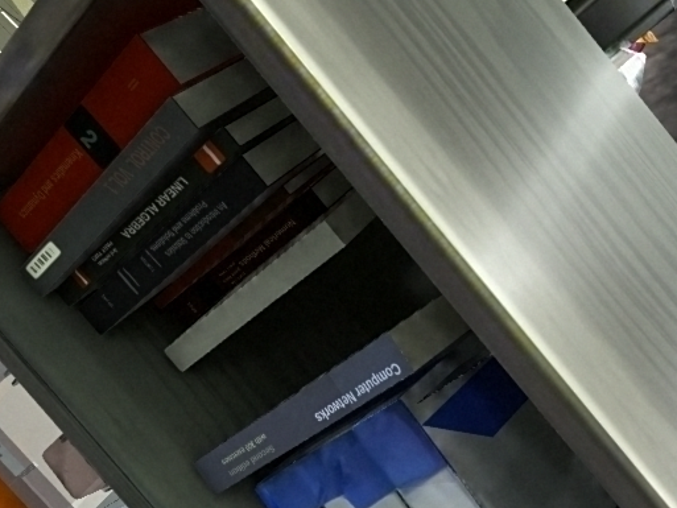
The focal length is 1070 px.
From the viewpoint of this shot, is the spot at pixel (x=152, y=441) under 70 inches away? yes
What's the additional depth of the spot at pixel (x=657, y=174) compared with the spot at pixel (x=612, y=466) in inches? 9.2 inches
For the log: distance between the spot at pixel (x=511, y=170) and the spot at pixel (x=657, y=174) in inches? 8.2 inches
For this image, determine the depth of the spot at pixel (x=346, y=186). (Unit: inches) 34.5 inches
